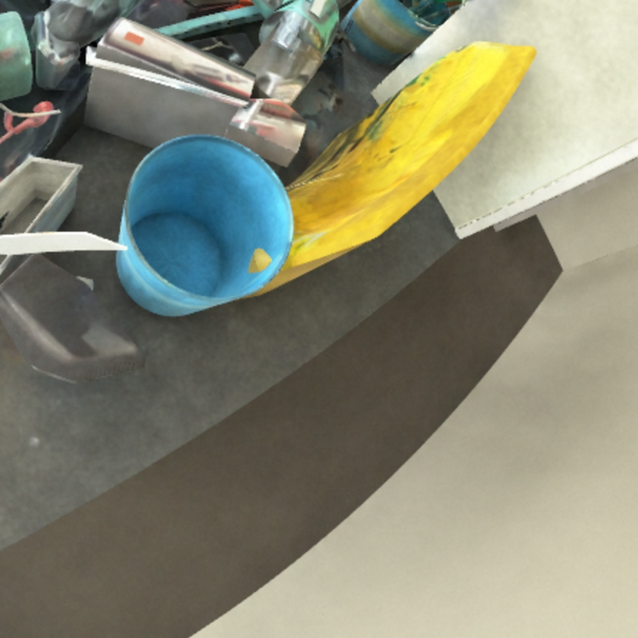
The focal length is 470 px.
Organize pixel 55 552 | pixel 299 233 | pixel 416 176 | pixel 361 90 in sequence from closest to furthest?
pixel 416 176, pixel 299 233, pixel 361 90, pixel 55 552

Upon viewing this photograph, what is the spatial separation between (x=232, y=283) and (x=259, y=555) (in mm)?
1386

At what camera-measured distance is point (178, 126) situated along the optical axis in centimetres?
37.2

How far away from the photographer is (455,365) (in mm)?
2056

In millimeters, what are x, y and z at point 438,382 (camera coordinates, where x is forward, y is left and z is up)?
(1986, -519, -278)

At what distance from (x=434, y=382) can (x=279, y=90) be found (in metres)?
1.752

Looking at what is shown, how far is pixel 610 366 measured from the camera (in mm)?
1526

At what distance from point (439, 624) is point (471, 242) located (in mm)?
1758

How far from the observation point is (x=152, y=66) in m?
0.300

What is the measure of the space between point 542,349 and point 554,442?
2.368 ft

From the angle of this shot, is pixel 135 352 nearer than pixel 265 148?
Yes

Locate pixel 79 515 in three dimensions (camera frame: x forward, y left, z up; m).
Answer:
(1.203, 0.686, -0.618)

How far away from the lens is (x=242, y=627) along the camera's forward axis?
1270 mm

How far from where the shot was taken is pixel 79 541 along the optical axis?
3.896 feet

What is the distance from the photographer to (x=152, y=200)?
364 mm

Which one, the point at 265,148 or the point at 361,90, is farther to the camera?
the point at 361,90

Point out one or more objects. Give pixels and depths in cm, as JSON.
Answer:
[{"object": "teal cordless drill", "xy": [82, 9], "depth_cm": 28.7}, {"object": "yellow plastic sack", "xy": [461, 96], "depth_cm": 37.7}, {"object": "silver box", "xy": [153, 86], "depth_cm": 32.2}, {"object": "blue plastic container", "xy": [243, 203], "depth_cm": 35.9}]

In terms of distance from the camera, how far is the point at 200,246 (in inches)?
16.30
